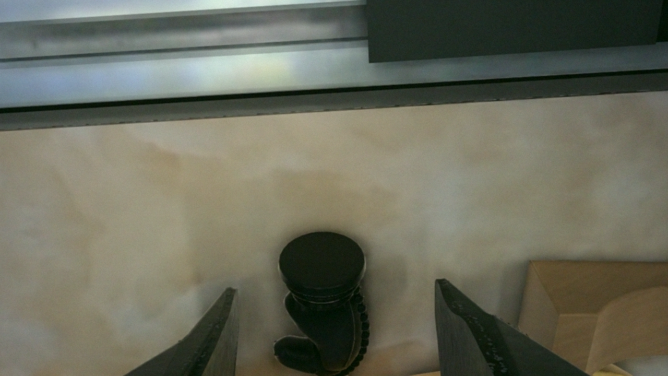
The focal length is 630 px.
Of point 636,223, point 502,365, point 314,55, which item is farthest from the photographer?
point 636,223

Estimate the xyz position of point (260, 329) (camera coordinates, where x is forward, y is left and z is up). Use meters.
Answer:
(0.179, 0.021, -0.040)

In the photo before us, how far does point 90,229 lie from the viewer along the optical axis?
16.5cm

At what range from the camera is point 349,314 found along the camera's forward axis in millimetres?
161

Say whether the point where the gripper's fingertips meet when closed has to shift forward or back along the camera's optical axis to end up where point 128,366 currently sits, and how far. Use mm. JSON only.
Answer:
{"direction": "forward", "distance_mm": 23}

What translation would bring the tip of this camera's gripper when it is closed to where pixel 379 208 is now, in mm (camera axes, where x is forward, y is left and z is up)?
(2, -11, 33)

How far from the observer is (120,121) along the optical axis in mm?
154

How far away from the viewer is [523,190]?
0.529 ft

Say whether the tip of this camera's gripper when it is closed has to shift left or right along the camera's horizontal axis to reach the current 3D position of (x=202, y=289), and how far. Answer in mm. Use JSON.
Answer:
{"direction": "left", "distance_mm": 37}

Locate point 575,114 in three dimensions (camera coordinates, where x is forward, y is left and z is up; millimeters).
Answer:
(153, -59, 18)

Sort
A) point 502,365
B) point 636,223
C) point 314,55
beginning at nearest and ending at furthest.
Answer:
1. point 502,365
2. point 314,55
3. point 636,223

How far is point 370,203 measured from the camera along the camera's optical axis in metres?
0.163

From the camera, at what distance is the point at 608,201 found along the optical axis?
0.163m

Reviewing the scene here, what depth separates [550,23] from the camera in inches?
5.13

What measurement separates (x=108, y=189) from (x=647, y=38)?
0.130 meters

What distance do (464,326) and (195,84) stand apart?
8.2cm

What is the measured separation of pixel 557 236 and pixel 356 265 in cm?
5.6

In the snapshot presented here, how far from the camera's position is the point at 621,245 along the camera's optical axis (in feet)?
0.553

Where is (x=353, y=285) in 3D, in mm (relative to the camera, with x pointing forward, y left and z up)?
(150, -5, -23)

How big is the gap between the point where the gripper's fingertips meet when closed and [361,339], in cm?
1.2

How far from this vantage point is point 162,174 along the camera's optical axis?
15.9cm

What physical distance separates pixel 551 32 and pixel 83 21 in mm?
103

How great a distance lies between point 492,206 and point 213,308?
2.95 inches

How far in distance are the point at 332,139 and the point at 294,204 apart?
2.0 cm

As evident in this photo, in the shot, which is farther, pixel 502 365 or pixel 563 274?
pixel 563 274

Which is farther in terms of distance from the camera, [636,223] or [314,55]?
[636,223]
